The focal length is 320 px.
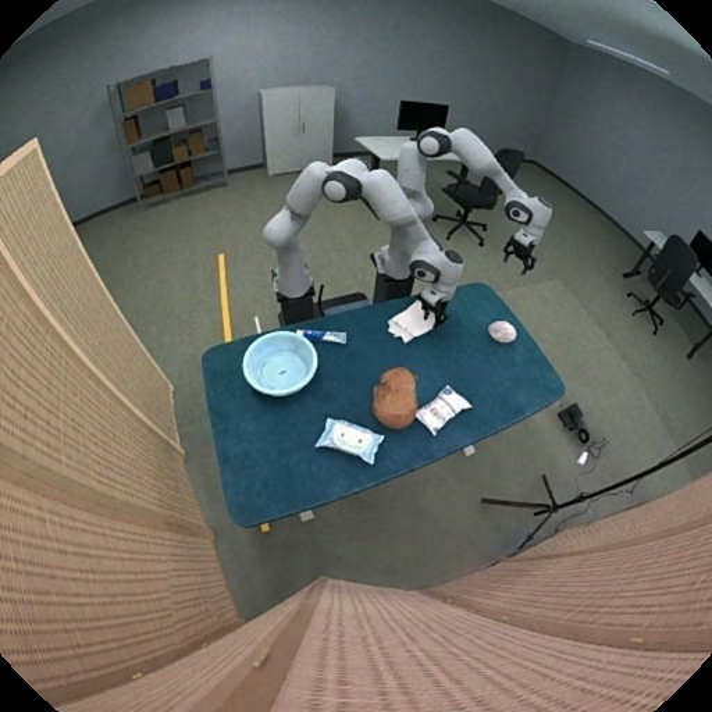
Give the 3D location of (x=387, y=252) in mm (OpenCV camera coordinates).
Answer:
(144, -478, 1419)

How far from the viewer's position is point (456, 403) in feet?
3.565

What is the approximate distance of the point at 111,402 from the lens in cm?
97.0

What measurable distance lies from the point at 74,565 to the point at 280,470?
675mm

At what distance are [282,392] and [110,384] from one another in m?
0.740

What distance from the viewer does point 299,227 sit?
110.9cm

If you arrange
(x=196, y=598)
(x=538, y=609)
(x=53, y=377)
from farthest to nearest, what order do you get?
(x=196, y=598), (x=53, y=377), (x=538, y=609)

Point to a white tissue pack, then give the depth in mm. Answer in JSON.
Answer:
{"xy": [448, 397], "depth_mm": 1102}

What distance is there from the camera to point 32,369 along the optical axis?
51.6 cm

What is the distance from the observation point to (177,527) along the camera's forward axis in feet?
3.364

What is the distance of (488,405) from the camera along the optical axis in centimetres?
112.5

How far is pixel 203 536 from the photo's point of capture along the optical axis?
1.261 m

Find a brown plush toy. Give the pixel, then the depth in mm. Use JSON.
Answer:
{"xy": [399, 384], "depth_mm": 954}

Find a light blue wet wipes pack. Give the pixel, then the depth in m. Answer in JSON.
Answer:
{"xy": [366, 438], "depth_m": 0.974}

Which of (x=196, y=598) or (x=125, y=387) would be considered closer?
(x=196, y=598)

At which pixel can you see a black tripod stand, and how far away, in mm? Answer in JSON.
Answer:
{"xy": [704, 442], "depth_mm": 535}

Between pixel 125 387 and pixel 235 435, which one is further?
pixel 125 387

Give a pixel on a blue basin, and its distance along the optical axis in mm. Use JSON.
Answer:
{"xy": [274, 355], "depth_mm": 1193}

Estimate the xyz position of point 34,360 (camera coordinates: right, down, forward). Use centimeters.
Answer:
(-84.0, 1.3, 53.2)

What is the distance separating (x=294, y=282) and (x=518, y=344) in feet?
3.340

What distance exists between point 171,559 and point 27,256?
111.5cm

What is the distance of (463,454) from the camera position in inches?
69.54
